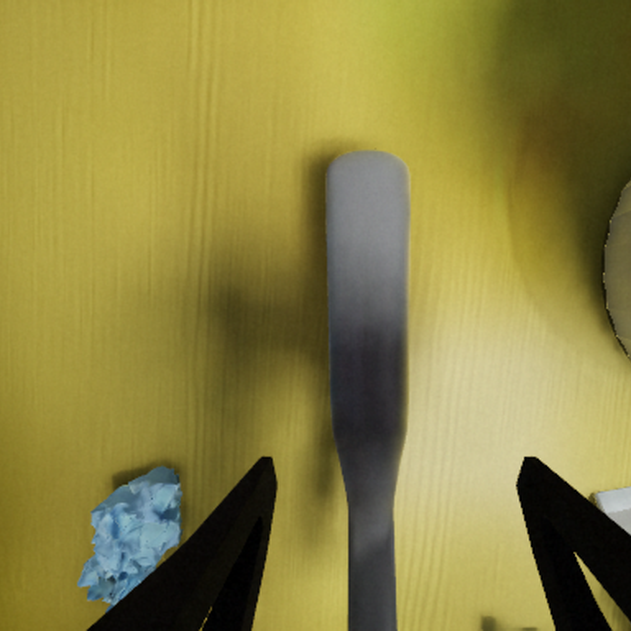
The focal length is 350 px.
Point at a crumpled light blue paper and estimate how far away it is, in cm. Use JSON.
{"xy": [142, 518], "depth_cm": 18.4}
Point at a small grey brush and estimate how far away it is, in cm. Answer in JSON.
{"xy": [370, 416], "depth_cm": 14.6}
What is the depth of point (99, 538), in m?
0.181
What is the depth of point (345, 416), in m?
0.147
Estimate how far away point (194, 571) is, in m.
0.062
